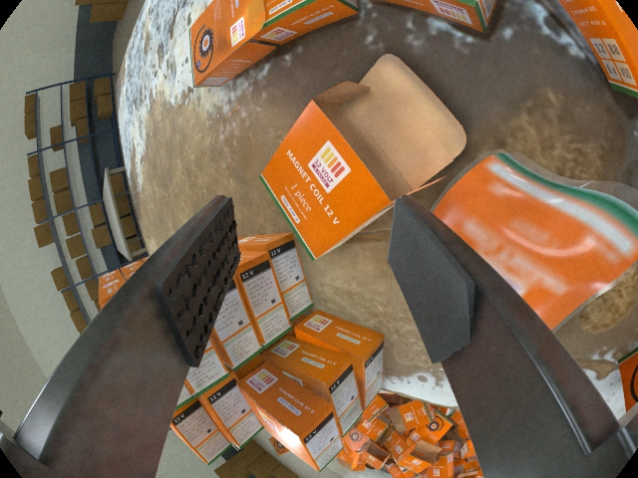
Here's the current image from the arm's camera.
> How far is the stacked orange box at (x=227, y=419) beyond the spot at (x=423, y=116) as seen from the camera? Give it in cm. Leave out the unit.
6.0
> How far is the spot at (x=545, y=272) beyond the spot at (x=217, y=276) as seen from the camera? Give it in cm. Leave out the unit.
5.8
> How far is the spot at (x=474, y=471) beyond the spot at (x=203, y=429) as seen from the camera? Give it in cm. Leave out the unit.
33.6
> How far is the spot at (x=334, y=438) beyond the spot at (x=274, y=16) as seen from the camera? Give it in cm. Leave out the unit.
4.9
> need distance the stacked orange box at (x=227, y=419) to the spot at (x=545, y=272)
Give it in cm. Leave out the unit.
33.0
